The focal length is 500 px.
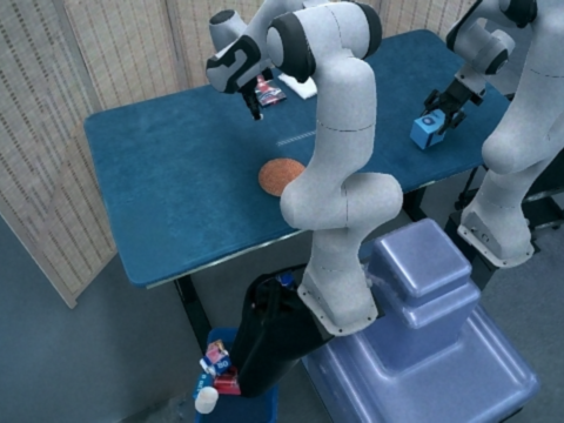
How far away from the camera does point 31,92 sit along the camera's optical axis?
1523 mm

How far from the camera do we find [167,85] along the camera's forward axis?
7.110 ft

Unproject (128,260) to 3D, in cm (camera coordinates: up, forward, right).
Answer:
(-13.0, 134.4, -40.6)

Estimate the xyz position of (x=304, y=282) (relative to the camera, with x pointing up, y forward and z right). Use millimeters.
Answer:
(-181, 1265, 59)

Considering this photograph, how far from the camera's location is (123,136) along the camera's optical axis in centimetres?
163.4

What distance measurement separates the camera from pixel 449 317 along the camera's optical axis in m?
1.326

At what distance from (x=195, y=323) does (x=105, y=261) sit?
495mm

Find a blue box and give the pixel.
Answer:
[436,119]

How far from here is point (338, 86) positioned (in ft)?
2.745

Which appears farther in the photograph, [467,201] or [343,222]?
[467,201]

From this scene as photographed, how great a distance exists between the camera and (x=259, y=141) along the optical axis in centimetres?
162.2

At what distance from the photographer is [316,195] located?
96.3 cm

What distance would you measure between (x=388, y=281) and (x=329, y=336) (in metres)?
0.253

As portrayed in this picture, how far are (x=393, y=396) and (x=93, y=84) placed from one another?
4.718 feet

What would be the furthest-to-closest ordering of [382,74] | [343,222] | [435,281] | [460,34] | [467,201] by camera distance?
1. [467,201]
2. [382,74]
3. [460,34]
4. [435,281]
5. [343,222]

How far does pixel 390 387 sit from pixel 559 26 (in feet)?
3.487

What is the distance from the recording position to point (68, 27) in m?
1.551

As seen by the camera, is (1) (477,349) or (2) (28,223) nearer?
(1) (477,349)
